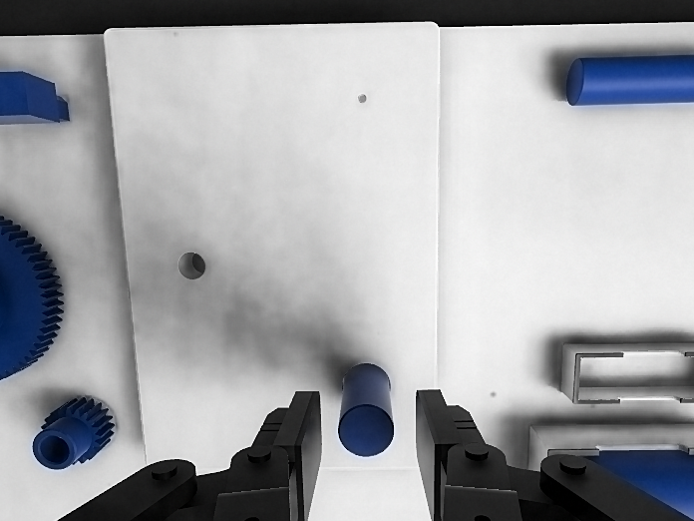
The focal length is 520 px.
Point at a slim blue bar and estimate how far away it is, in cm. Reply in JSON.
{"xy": [685, 81], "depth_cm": 16.2}
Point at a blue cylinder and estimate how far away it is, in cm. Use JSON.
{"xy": [364, 427], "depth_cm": 14.7}
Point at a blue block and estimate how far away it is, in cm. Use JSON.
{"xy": [6, 96], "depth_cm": 15.4}
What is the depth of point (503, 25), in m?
0.18
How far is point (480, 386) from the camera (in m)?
0.20
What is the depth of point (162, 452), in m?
0.19
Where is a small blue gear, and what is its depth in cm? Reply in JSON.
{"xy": [70, 432], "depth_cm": 18.0}
